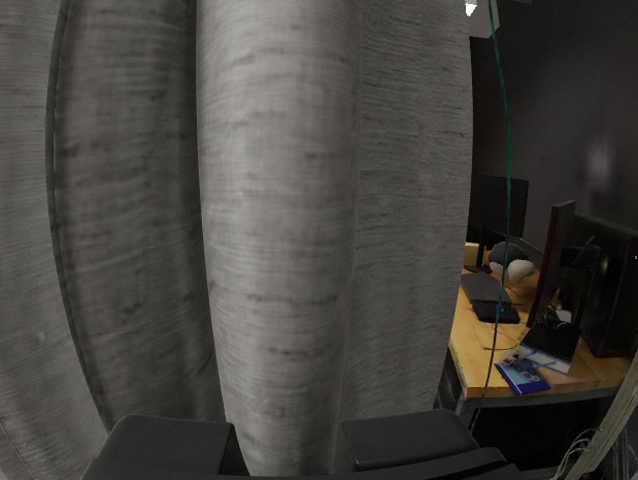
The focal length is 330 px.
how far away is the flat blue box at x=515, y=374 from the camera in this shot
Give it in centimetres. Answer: It's 89.5cm away.
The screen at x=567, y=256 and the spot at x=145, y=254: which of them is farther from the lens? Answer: Farther: the screen at x=567, y=256
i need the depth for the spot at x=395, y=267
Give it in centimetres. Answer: That's 21.1cm.
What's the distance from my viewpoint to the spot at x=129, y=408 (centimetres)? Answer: 6.8cm.
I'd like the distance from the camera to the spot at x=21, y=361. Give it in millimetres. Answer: Somewhere near 97mm.
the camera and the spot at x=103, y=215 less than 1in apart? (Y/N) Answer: N
